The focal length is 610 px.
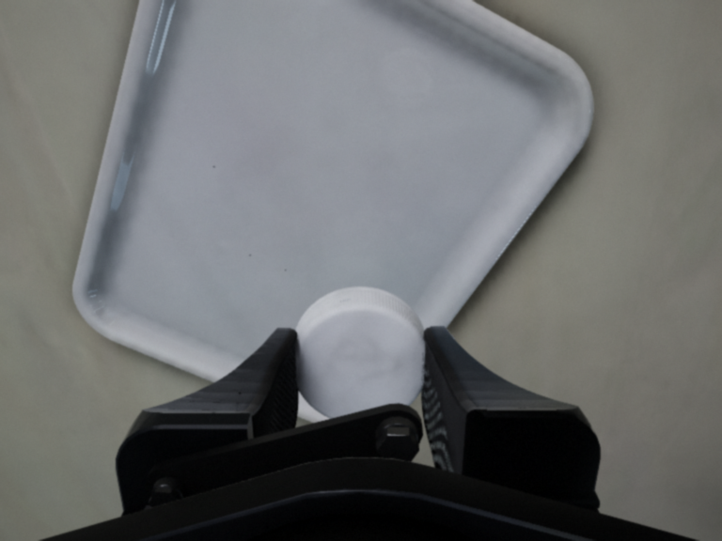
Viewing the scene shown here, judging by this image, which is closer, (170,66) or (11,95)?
(170,66)

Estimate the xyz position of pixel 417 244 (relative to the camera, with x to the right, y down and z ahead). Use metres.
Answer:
(0.030, -0.013, 0.318)

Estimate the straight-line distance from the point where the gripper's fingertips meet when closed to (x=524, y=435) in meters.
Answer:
0.078

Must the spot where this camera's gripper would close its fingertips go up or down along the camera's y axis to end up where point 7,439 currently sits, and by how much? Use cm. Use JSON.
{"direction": "down", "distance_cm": 9.9}

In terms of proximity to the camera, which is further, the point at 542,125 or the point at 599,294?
the point at 599,294

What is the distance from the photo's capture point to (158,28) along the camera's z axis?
0.867 ft

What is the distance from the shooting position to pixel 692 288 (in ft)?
1.046

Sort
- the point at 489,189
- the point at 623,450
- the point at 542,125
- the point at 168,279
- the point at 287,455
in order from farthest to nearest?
1. the point at 623,450
2. the point at 168,279
3. the point at 489,189
4. the point at 542,125
5. the point at 287,455

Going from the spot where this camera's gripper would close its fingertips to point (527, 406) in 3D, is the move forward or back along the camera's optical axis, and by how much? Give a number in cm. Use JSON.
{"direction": "back", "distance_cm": 6.7}

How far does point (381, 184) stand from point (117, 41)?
0.451ft

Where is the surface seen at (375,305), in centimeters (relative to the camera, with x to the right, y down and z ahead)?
(0.4, 1.0, 17.1)

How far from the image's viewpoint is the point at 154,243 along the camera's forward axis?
33.7 cm

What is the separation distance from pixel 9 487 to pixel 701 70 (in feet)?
1.817

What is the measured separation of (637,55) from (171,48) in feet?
0.662

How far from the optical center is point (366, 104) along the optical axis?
0.280m

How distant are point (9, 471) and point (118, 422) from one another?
128 mm

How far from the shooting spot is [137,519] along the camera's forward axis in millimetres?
94

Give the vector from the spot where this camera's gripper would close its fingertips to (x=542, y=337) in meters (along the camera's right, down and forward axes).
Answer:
(0.103, 0.010, 0.165)

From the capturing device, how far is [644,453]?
39.1cm

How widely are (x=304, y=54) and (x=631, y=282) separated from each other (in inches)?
7.93

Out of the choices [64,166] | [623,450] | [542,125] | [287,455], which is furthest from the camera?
[623,450]

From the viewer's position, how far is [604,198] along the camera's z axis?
0.296m

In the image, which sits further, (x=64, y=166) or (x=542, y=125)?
(x=64, y=166)

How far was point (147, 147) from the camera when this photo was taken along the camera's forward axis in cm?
30.4

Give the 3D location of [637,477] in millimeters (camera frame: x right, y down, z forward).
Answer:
(183, 137, 405)

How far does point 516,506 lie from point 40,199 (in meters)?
0.321

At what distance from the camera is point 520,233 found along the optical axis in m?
0.312
